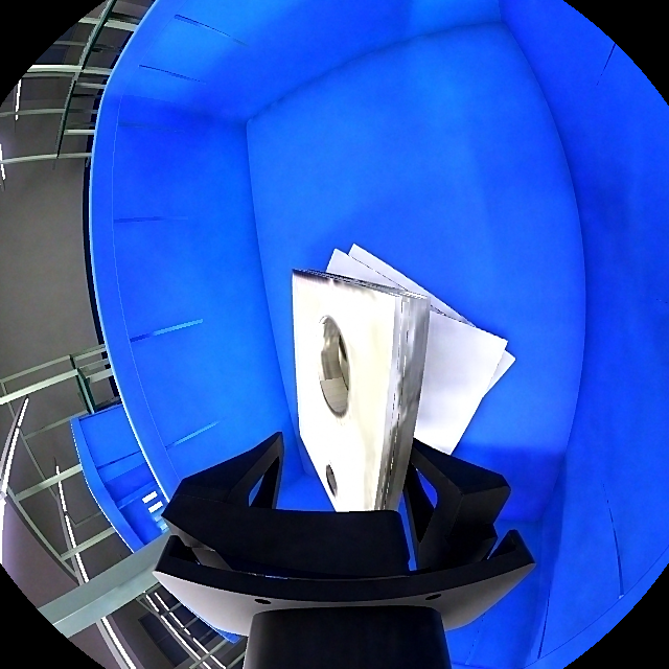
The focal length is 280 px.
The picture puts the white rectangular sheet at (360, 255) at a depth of 21.7 cm.
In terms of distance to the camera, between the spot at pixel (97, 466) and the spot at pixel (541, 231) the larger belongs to the spot at pixel (97, 466).
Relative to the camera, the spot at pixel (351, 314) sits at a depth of 12.4 cm.
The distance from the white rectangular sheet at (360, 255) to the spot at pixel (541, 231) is 14.0 cm.
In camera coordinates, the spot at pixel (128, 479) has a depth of 31.5 cm.
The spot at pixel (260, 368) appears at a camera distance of 28.5 cm.
